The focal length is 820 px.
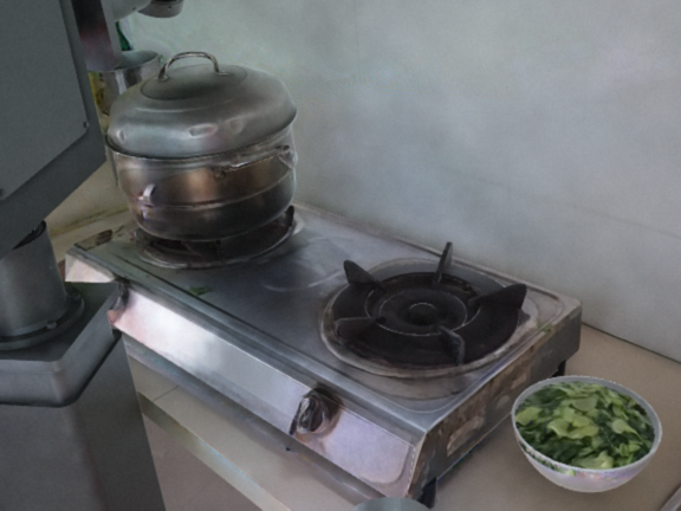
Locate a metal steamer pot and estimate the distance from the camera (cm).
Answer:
(167,129), 109.6 cm

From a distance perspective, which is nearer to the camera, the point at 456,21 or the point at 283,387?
the point at 283,387

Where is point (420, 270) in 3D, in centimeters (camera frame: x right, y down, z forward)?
(10.9, 2.0, 111.8)

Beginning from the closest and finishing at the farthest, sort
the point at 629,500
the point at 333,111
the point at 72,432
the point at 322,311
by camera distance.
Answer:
the point at 629,500 < the point at 72,432 < the point at 322,311 < the point at 333,111

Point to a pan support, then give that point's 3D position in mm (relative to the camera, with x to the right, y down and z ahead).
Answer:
[351,323], at (14, 82, 987)

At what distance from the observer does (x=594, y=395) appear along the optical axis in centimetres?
89.8

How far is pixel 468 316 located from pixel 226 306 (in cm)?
32.5

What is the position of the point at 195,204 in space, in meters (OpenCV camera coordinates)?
(-0.203, -0.072, 1.138)

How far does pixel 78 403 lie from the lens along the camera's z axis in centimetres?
94.5

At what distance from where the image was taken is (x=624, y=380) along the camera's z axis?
3.503 feet

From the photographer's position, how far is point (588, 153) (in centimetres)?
107.3

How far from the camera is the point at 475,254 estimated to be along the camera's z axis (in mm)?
1295

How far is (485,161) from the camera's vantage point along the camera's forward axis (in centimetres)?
120.5

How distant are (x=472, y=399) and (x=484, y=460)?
10.0cm

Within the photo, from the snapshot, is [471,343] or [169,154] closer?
[471,343]

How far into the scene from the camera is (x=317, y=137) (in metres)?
1.47

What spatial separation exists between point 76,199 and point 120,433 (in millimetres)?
809

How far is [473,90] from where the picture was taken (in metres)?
1.17

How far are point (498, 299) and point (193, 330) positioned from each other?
0.40 metres
